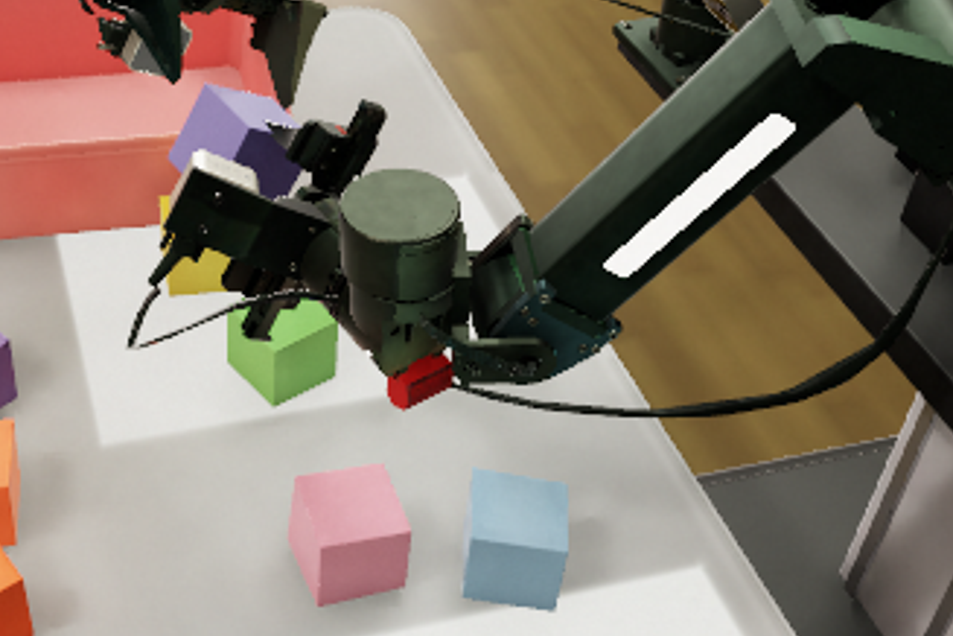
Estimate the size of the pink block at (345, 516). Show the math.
True span ≈ 8.4 cm
Opposite edges: (335, 469), (363, 597)
Span in pixels = √((363 - 335)² + (597 - 469)²) = 131 px
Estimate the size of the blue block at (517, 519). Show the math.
True span ≈ 8.2 cm
Opposite edges: (504, 603), (525, 475)
Span in pixels = √((525 - 504)² + (603 - 475)²) = 130 px
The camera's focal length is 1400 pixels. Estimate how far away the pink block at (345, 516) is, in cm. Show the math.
Depth = focal length × true span / span in pixels = 1400 × 8.4 / 131 = 89.8 cm
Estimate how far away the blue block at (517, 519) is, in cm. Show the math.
Depth = focal length × true span / span in pixels = 1400 × 8.2 / 130 = 88.3 cm
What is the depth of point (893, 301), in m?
1.041
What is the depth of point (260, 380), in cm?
104.0
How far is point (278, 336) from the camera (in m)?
1.016
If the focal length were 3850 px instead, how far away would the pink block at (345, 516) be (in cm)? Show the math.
Depth = focal length × true span / span in pixels = 3850 × 8.4 / 131 = 246.9 cm
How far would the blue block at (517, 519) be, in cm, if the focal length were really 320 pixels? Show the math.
Depth = focal length × true span / span in pixels = 320 × 8.2 / 130 = 20.2 cm
